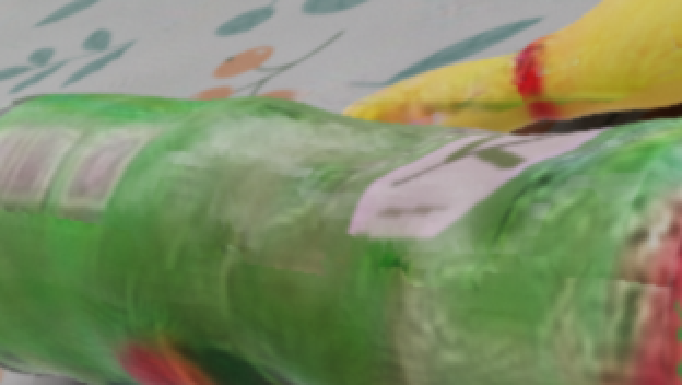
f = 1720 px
For point <226, 158> and point <541, 235>, how much farther from the camera is the first (metres)? Roughly is fine. Answer in JSON. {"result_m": 0.07}
What's the distance from my viewpoint to the green chips can at <350, 239> (metres)? Roughly is fine. Answer in JSON. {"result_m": 0.29}
Camera-to-point <18, 320> range (metres)? Roughly is fine. Answer in JSON. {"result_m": 0.37}
which is deeper point <606, 149> or point <195, 108>
Answer in JSON. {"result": "point <195, 108>"}
How far back from the lens is point <331, 322> (metres)? Roughly is fine. Answer in JSON. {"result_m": 0.29}
Report the depth value at point <536, 375>. [metres] Roughly is fine. Answer in JSON. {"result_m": 0.26}
need distance point <331, 322> to point <541, 235>
[metres] Roughly is fine. Answer in JSON. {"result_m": 0.05}
